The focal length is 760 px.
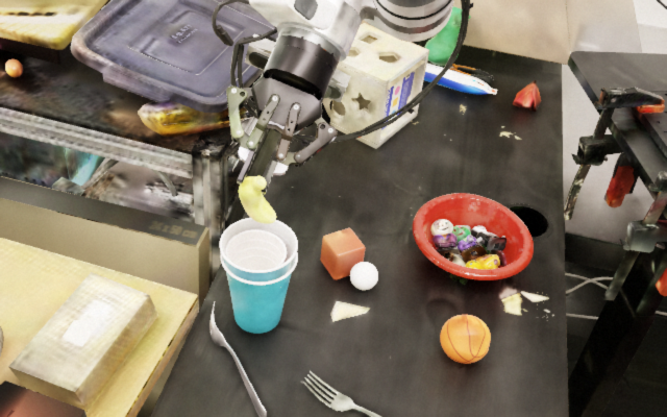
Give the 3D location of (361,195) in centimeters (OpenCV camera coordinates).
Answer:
(4.5, -2.1, 122.3)

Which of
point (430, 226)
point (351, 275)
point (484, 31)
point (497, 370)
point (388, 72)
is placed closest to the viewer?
point (497, 370)

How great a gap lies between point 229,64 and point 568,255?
136.1cm

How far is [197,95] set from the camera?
1.126 metres

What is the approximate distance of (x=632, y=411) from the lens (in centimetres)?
185.2

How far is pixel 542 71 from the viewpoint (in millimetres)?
1568

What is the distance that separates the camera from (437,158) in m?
1.313

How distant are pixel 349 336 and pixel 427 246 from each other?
0.174 metres

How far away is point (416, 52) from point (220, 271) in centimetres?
52.3

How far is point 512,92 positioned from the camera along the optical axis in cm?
149.7

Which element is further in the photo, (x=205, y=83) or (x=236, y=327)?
(x=205, y=83)

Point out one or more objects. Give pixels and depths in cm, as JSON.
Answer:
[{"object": "orange-red block", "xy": [347, 249], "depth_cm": 105.5}, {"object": "white ball", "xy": [361, 271], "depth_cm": 104.6}, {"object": "teal cup", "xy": [260, 308], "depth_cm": 95.0}, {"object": "small tan box", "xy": [102, 335], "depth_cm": 88.6}, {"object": "yellow banana", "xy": [261, 214], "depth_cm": 87.9}, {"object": "red bowl", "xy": [464, 211], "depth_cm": 116.6}]

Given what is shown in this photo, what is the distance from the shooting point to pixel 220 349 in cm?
97.2

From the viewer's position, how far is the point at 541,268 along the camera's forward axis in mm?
1132

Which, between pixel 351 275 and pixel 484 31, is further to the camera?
pixel 484 31

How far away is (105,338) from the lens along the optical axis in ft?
2.896

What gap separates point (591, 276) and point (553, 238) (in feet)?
3.613

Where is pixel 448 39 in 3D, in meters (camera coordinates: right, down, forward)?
(0.228, -0.335, 1.494)
